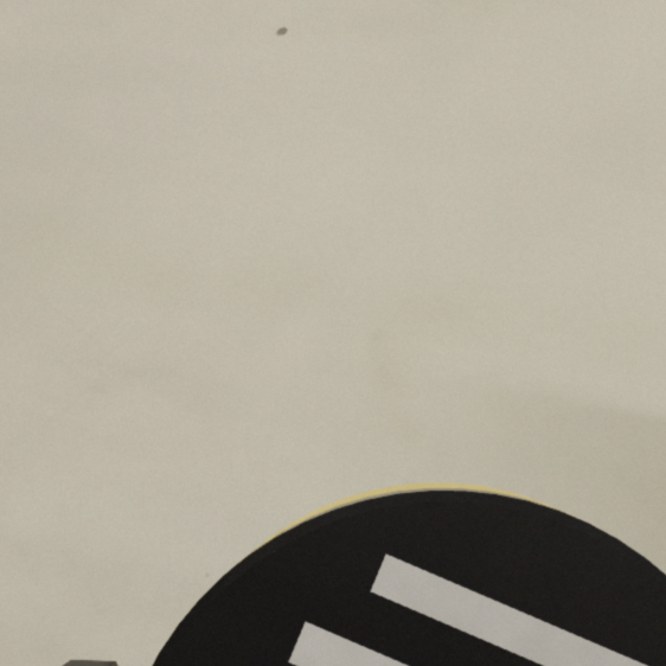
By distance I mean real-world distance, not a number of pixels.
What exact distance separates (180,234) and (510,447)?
138 millimetres

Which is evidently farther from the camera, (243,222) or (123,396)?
(243,222)

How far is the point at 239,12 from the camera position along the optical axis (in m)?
0.514

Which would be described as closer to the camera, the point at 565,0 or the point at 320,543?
the point at 320,543

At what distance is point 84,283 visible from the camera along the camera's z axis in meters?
0.454

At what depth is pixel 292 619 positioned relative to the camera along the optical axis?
10.9cm

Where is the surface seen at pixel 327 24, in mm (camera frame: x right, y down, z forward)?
(-2, -105, 496)

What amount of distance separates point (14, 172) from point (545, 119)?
0.182m

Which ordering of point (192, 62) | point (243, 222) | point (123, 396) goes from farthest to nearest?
point (192, 62) → point (243, 222) → point (123, 396)

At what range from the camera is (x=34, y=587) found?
390 millimetres

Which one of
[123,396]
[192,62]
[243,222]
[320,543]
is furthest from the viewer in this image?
[192,62]

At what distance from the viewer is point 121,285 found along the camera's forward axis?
17.68 inches

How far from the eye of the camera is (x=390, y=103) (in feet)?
1.517

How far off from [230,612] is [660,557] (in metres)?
0.248

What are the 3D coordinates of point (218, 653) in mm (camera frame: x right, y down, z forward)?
(-8, 24, 109)

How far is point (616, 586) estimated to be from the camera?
4.27 inches

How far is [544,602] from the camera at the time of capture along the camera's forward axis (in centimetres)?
10.9

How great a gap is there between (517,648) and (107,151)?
1.313ft

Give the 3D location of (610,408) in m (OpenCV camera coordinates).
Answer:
(0.071, 0.019, 0.369)

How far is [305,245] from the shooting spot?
43.6 centimetres

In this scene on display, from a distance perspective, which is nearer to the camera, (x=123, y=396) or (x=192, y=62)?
(x=123, y=396)

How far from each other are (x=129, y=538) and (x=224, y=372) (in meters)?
0.055

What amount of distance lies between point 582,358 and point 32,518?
156 millimetres
